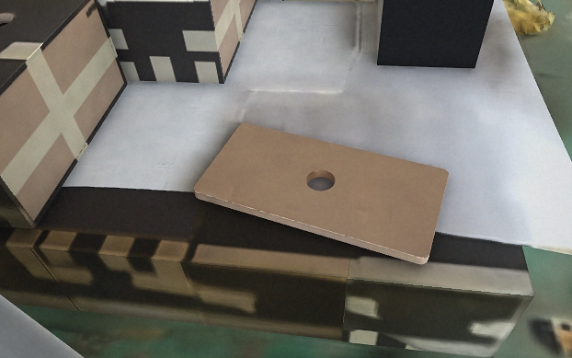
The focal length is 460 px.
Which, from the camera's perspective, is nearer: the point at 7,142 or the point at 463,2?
the point at 7,142

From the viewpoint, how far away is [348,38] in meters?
0.584

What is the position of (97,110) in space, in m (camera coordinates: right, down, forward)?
(-0.196, -0.071, 0.477)

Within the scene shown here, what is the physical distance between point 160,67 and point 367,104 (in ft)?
0.777

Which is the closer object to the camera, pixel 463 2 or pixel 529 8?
pixel 463 2

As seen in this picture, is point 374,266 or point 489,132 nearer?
point 374,266

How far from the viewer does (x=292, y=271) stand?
0.350 meters

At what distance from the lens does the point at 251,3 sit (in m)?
0.637

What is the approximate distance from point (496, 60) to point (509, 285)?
1.003 ft

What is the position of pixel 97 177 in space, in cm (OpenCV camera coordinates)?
(-17.7, -0.2, 43.0)

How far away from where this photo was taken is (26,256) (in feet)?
1.282

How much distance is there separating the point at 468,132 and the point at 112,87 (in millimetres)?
379

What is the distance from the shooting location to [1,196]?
360mm

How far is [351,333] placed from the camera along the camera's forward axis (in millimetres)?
407

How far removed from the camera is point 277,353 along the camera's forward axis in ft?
1.845

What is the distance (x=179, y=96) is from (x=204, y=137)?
8.2cm

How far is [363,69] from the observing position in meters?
0.533
